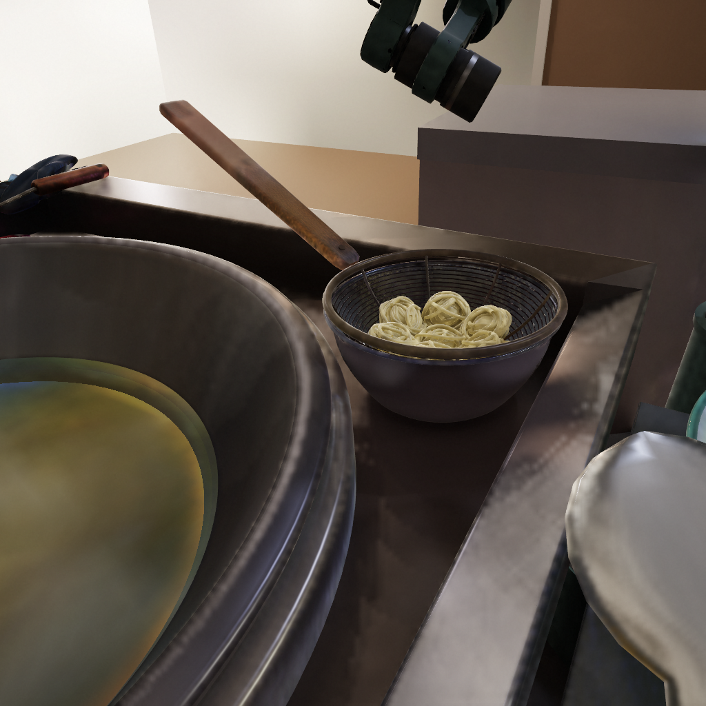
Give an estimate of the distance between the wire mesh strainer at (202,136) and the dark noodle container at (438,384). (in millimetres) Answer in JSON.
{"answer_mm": 359}
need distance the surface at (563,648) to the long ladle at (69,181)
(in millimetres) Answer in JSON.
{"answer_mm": 1073}
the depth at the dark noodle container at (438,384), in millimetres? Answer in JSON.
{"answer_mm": 391}
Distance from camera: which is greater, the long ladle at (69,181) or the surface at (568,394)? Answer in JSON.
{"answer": "long ladle at (69,181)"}
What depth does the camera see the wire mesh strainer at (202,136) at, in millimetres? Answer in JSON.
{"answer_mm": 572}
